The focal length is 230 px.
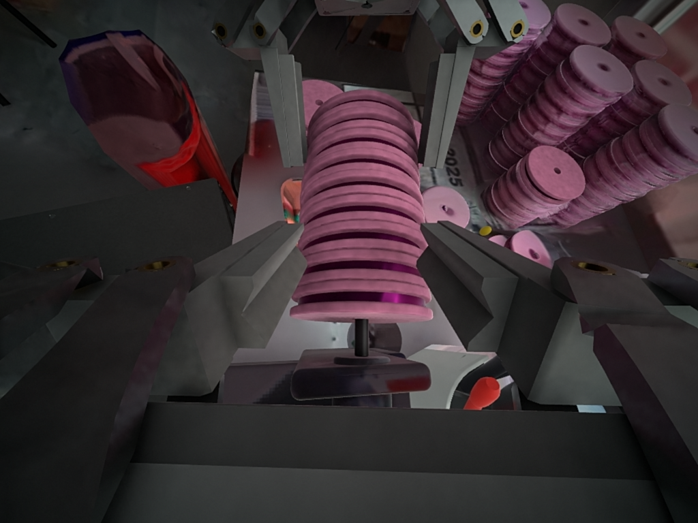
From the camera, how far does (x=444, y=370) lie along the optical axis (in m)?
0.22

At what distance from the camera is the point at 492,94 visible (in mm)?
415

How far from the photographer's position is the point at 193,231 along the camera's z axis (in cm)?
48.7

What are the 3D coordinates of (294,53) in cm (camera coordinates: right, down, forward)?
(-30.7, -116.6, 129.8)

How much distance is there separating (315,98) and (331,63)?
1351 mm

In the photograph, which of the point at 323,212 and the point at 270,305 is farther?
the point at 323,212

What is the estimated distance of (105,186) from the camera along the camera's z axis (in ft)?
2.98

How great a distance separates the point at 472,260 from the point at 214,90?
59.88 inches

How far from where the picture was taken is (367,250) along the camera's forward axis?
116 millimetres

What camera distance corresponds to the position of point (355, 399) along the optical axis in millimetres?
118

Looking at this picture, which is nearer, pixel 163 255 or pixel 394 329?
pixel 394 329

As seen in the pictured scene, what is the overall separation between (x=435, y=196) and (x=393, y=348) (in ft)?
0.82

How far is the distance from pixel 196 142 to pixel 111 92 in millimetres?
192

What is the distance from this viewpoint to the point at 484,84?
0.39m

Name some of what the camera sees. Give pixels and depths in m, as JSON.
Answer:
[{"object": "pink spool", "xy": [557, 168], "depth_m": 0.322}]

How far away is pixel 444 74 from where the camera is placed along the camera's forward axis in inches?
4.93

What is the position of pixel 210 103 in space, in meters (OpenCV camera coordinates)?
(-0.658, -0.756, 1.106)

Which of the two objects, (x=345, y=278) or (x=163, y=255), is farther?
(x=163, y=255)
